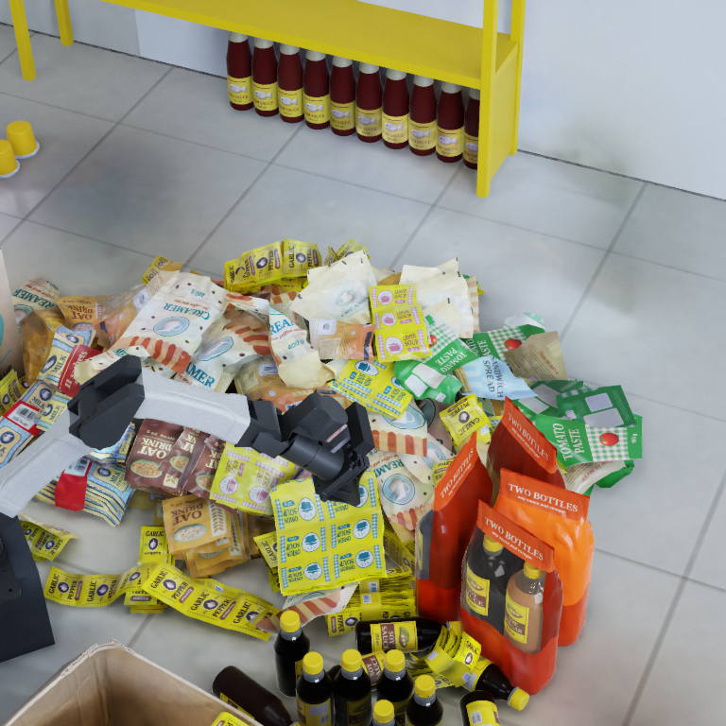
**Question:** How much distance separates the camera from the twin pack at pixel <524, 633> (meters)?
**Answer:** 2.57 metres or so.

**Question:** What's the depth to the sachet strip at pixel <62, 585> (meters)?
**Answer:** 2.85 metres from the camera.

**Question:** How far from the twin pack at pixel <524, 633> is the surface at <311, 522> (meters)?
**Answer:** Approximately 0.44 metres.

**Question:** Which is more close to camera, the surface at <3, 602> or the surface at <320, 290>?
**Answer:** Closer: the surface at <3, 602>

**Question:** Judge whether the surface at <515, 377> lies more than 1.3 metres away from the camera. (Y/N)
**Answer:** Y

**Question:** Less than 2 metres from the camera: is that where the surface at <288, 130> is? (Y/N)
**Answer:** N

